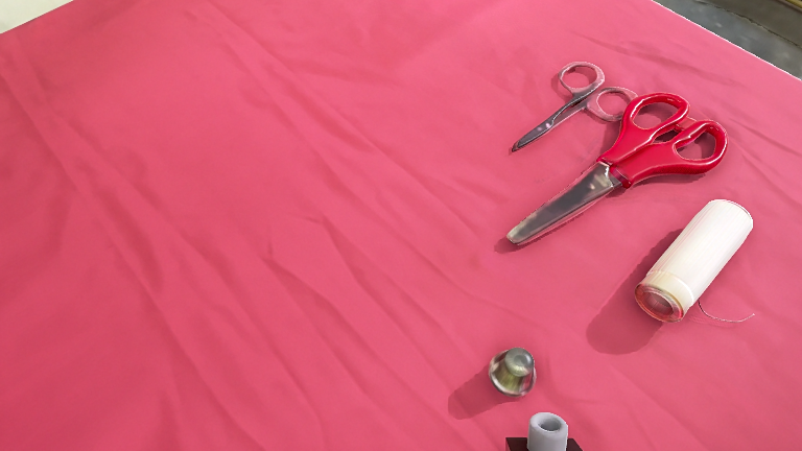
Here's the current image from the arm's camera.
The up/down offset of the small silver scissors at x=531, y=136 from the tool axis, in the tool frame, is 12.8 centimetres up.
For the arm to point straight at the red handled scissors at x=638, y=157, its up/down shift in the gripper's own frame is 11.5 centimetres up.
For alignment with the white thread spool at x=667, y=305, the direction of travel is right.
In the gripper's forward direction, the gap from the tips to the white thread spool at x=667, y=305 measures 4.9 centimetres.
